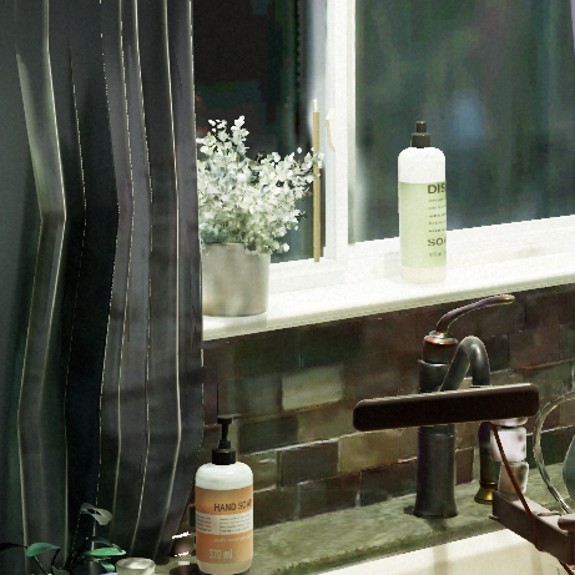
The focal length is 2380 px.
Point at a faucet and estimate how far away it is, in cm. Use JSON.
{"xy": [435, 478], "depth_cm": 302.4}
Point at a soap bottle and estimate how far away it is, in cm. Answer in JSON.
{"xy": [423, 232], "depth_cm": 312.6}
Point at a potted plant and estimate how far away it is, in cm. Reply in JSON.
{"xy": [231, 292], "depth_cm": 289.2}
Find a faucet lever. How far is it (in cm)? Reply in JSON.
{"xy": [444, 348], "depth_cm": 300.2}
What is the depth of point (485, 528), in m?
3.042
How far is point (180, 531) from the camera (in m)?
2.853
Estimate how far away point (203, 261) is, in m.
2.893
